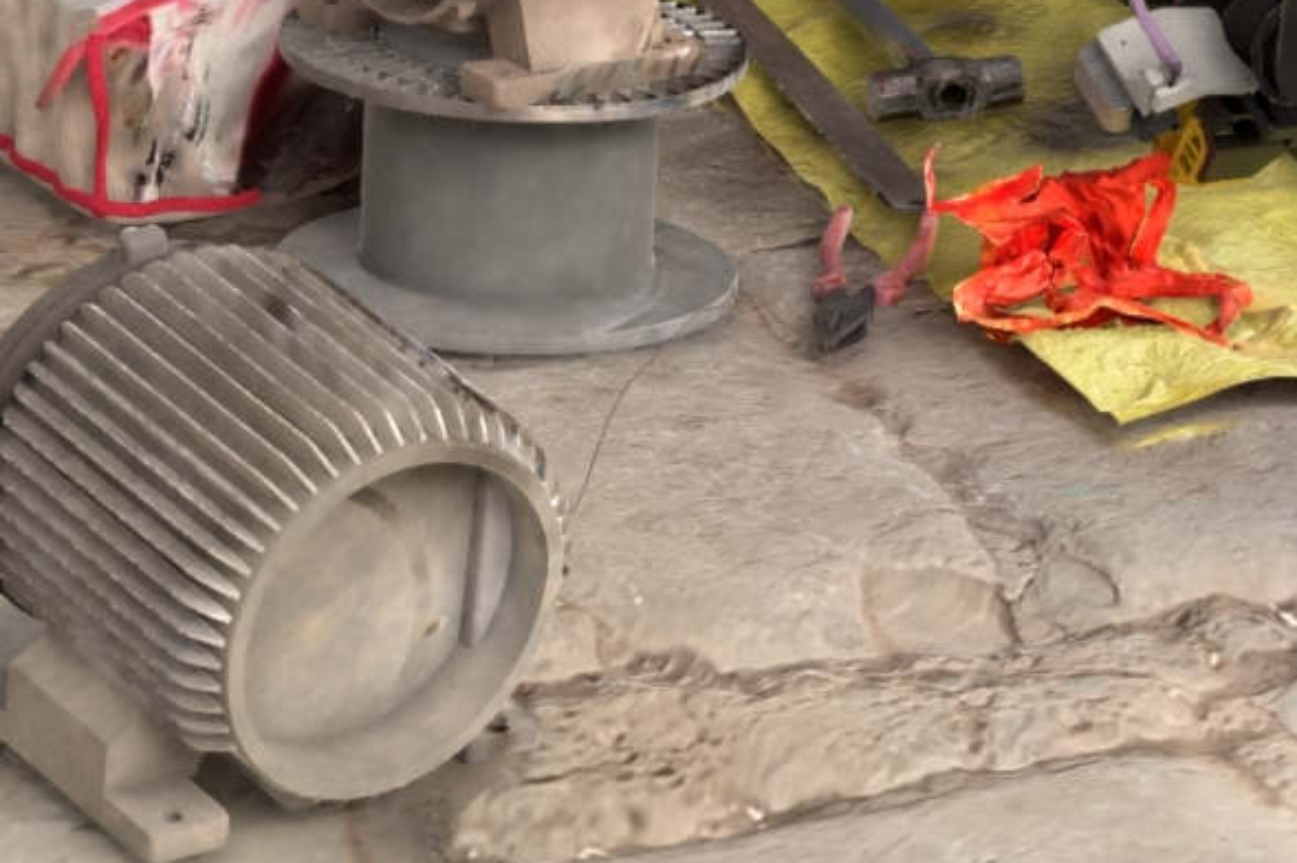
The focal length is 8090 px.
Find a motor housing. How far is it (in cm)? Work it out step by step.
Pixel: (278, 461)
Edge pixels: (286, 255), (286, 807)
Size in pixels = 807 - 255 = 552 px
Actual size ≈ 25.4 cm
Depth = focal length * actual size / size in pixels = 8090 * 25.4 / 552 = 372.3 cm
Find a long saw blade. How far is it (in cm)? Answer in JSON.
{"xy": [751, 25], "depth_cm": 464.9}
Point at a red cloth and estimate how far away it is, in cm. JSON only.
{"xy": [1029, 258], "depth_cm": 419.7}
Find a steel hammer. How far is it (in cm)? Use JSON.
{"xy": [908, 95], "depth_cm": 451.7}
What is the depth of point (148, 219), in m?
4.311
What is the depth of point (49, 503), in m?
3.598
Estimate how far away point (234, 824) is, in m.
3.603
